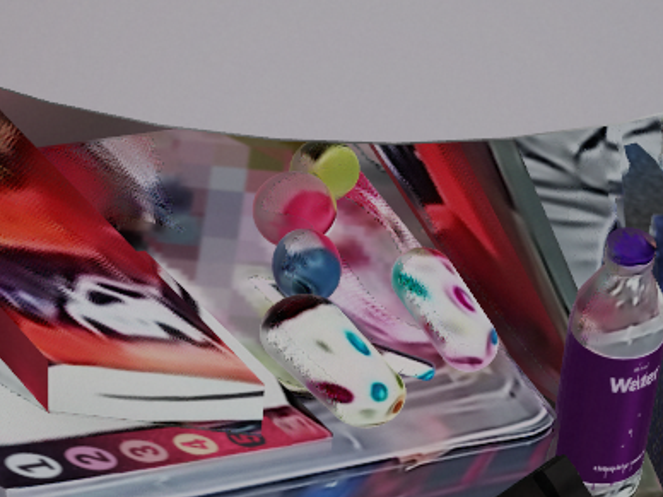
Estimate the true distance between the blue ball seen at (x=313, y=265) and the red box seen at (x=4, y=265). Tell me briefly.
Just about 0.20 m.
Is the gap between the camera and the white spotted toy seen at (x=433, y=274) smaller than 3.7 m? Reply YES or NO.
YES
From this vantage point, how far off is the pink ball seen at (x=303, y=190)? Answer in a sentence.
The depth is 1.90 m.
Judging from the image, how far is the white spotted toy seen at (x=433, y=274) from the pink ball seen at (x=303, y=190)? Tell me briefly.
approx 0.11 m
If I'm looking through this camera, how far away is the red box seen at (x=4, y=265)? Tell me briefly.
Estimated at 1.80 m.
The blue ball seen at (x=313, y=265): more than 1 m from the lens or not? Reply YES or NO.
YES
